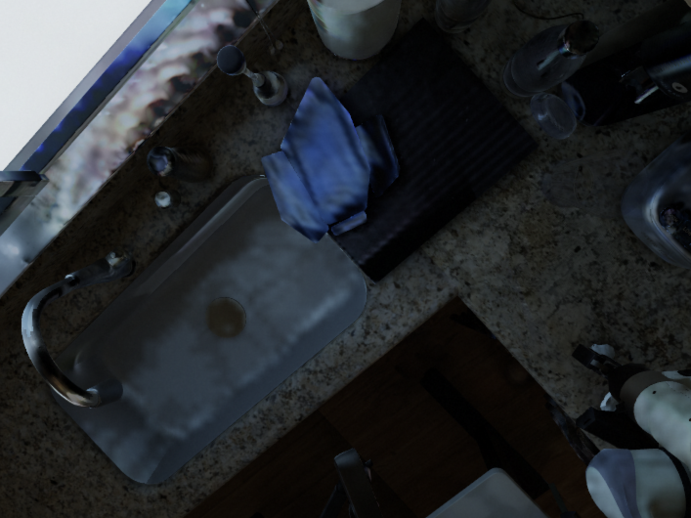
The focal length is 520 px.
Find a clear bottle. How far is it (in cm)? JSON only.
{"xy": [532, 65], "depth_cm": 77.9}
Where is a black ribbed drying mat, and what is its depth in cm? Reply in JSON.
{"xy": [435, 186], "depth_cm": 99.5}
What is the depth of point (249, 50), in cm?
94.6
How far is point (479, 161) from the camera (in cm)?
97.4
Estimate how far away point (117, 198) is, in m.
1.07
